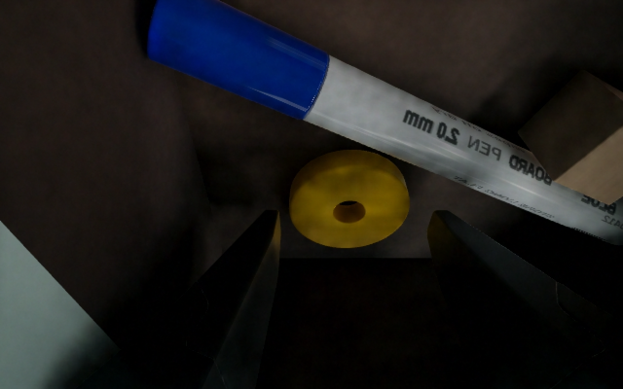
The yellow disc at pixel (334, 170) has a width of 35 millimeters.
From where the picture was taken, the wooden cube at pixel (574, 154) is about 77 millimeters away.
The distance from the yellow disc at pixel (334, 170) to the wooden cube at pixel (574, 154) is 55 millimeters.
